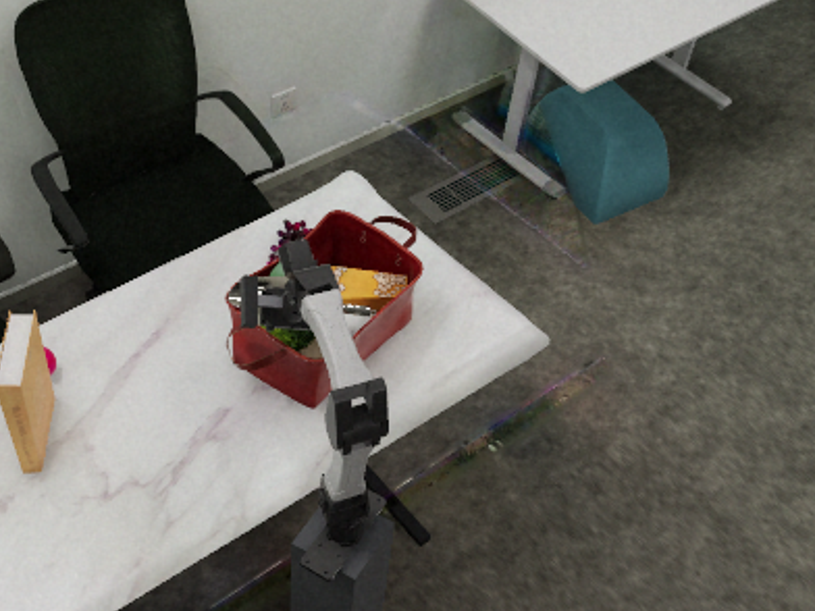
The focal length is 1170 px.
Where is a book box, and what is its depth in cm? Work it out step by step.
Pixel: (32, 414)
Edge pixels: (8, 319), (41, 467)
Size in pixels = sqrt((41 - 8)^2 + (467 - 319)^2) = 152 px
Actual size ≈ 29.5 cm
Depth = focal length * actual size / size in pixels = 1170 * 29.5 / 152 = 227.1 cm
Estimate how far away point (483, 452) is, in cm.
324.7
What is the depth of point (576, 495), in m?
3.191
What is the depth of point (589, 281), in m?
3.759
